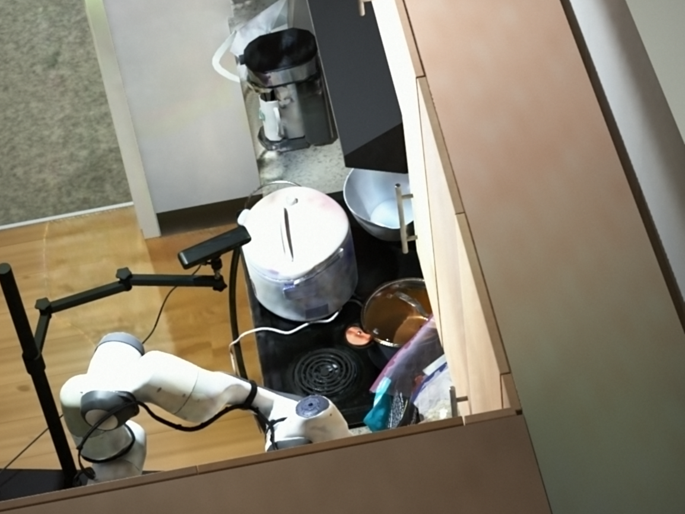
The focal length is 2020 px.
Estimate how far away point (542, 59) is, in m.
3.725
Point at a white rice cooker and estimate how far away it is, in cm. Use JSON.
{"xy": [298, 215], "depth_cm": 499.4}
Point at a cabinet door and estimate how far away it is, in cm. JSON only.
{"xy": [484, 365], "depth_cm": 343.8}
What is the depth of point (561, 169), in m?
3.520
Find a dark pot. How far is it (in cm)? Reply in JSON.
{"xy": [364, 343], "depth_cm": 482.4}
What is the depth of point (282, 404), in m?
4.267
